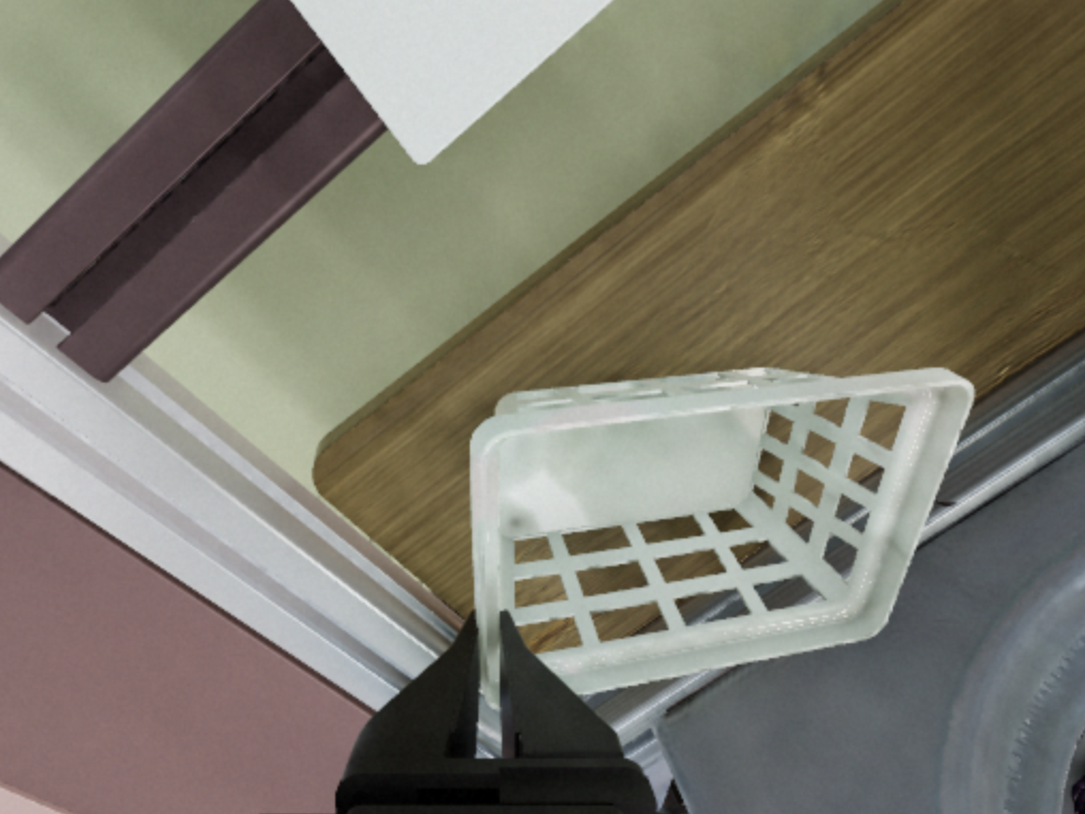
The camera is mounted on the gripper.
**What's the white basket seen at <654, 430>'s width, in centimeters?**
10.1cm

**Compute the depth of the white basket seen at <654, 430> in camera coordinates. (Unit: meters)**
0.243m

